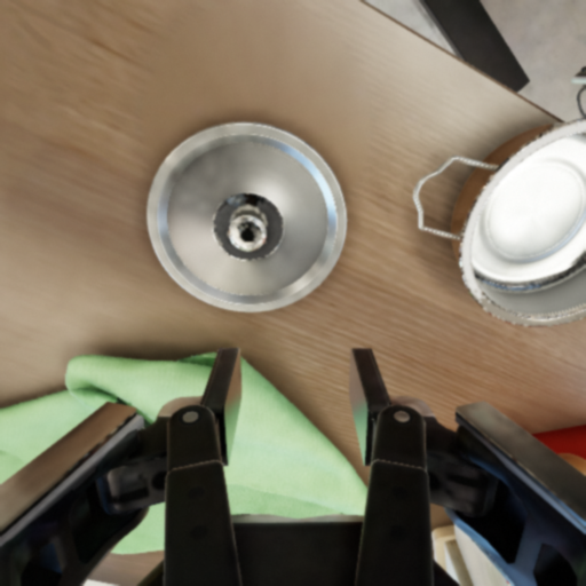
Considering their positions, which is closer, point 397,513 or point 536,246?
point 397,513

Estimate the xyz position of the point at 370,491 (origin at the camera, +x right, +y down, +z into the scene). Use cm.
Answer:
(1.5, 3.9, 8.3)

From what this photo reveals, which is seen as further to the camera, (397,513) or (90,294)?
(90,294)

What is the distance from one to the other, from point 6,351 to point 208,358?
117 mm

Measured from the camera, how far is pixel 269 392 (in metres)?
0.247

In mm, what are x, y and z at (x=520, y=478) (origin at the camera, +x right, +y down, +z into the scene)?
(49, 40, 91)

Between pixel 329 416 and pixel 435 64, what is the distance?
8.19 inches

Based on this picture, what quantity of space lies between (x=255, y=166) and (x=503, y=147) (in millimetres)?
114

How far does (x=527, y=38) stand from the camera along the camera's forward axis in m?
0.809

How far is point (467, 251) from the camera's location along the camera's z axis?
0.193 m

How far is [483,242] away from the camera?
224mm

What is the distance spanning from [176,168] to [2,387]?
17.9 cm

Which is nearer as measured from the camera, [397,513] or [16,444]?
[397,513]

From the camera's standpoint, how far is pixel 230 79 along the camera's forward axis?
0.602 feet

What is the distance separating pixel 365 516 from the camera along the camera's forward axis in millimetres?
78

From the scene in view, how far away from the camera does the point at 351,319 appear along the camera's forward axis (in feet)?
0.804

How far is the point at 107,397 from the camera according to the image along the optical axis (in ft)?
0.769
